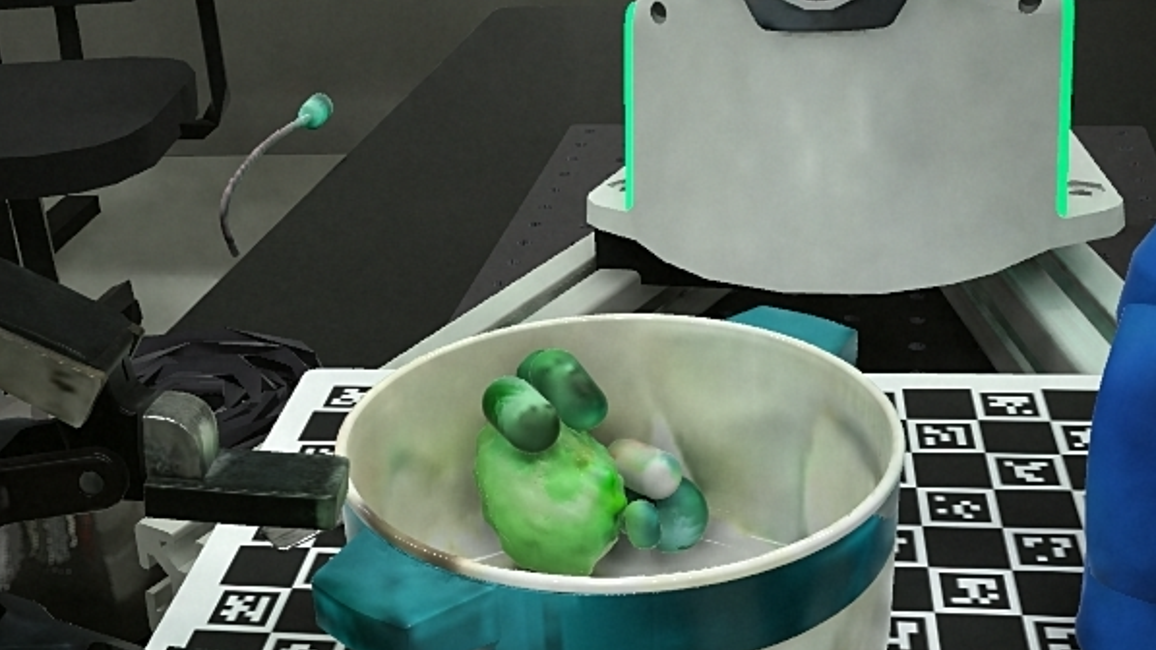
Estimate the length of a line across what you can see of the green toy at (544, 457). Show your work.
Actual size ≈ 5.2 cm
Edge pixels: (509, 377), (593, 566)
Size in the image = √((593 - 509)² + (566 - 377)²) = 207 px
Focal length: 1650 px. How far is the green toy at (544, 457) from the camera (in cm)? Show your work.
Distance = focal length × actual size / size in the image = 1650 × 5.2 / 207 = 41.4 cm
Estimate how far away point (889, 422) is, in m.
0.360
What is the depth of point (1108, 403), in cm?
32.9
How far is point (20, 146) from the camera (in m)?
2.058
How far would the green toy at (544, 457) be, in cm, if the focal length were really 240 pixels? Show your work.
Distance = focal length × actual size / size in the image = 240 × 5.2 / 207 = 6.0 cm
